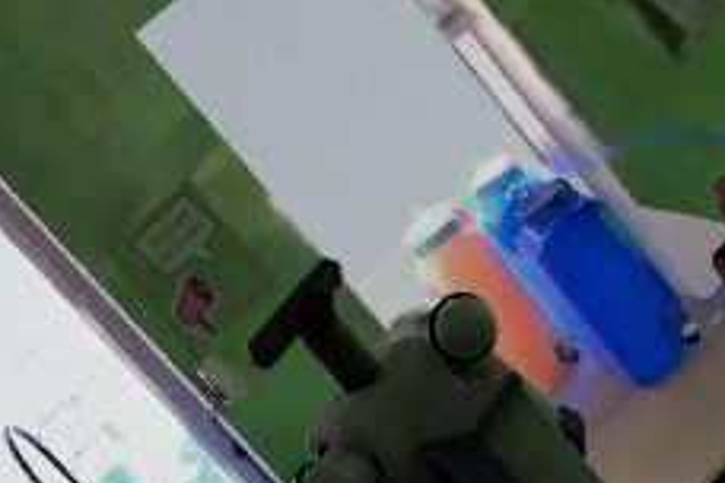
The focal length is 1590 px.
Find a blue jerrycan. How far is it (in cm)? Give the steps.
Pixel: (593, 290)
Edge pixels: (523, 187), (673, 370)
Apparent size = sqrt((673 - 523)^2 + (370 - 187)^2) = 237 px
True size ≈ 44.5 cm
Distance from the camera = focal length * true size / apparent size = 1590 * 44.5 / 237 = 298.5 cm
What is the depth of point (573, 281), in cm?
289.1
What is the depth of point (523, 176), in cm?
323.1
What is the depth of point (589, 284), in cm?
289.9
